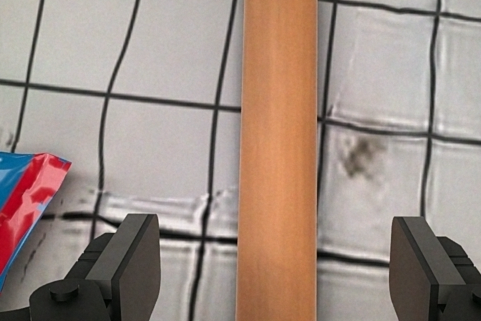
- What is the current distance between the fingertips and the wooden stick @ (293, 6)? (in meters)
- approx. 0.093m
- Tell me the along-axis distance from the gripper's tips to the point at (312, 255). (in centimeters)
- approx. 4.4cm
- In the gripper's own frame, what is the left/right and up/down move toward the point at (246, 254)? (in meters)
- left: 0.009m, down: 0.020m
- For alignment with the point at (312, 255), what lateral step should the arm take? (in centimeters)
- right: 1.2cm
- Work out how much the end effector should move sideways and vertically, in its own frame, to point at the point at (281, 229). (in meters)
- right: 0.002m, down: 0.011m
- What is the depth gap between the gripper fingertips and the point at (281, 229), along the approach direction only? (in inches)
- approx. 1.6in
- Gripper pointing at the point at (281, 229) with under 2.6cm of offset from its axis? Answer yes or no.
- yes
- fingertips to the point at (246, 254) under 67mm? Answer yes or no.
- yes
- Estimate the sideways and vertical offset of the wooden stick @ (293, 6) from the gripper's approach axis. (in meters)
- right: 0.006m, up: 0.056m
